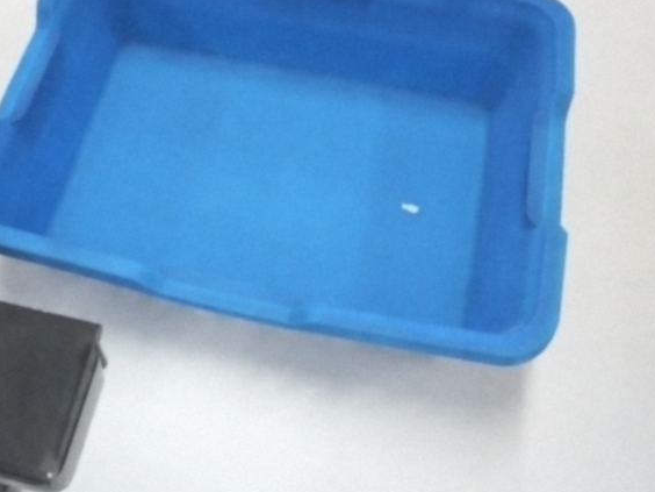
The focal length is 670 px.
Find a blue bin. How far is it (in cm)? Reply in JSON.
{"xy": [210, 180], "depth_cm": 44.5}
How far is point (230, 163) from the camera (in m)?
0.450
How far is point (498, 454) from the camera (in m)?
0.374
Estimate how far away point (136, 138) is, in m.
0.460
